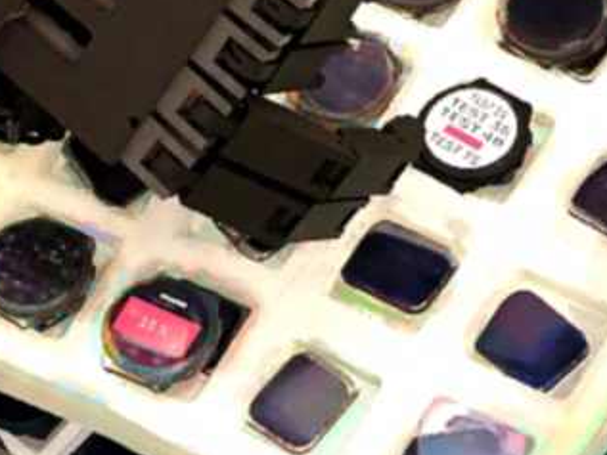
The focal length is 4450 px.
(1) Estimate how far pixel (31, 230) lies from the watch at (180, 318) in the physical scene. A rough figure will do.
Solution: approximately 0.1 m
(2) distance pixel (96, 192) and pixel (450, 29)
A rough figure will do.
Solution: approximately 0.2 m
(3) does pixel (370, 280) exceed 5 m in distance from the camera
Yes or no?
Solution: no
